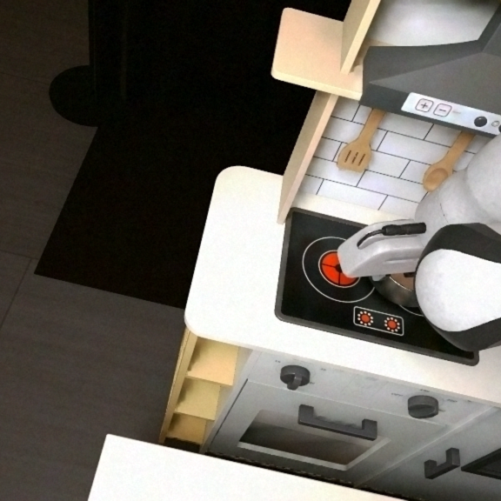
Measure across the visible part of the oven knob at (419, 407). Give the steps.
Actual span ≈ 3.8 cm
Edges: (408, 407), (438, 407)
Span in pixels = 438 - 408 = 30 px
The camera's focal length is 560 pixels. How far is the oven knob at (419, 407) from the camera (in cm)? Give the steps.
Depth = focal length · actual span / span in pixels = 560 · 3.8 / 30 = 70.9 cm
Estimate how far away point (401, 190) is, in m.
0.811
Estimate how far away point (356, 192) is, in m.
0.829
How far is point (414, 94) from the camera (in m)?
0.558
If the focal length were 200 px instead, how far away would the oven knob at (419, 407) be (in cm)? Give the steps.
Depth = focal length · actual span / span in pixels = 200 · 3.8 / 30 = 25.3 cm
